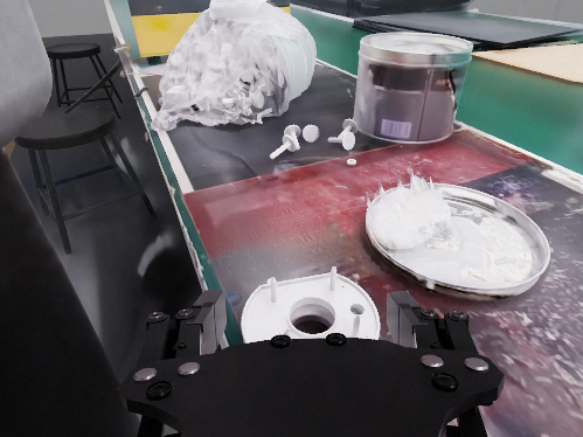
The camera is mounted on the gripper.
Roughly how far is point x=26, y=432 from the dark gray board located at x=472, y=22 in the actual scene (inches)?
52.5 inches
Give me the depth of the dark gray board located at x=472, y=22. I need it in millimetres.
1098 millimetres
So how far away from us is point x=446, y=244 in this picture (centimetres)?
28.1 centimetres
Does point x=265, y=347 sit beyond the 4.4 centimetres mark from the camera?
Yes
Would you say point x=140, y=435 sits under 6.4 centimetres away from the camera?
No
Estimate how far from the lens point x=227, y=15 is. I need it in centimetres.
52.6 centimetres
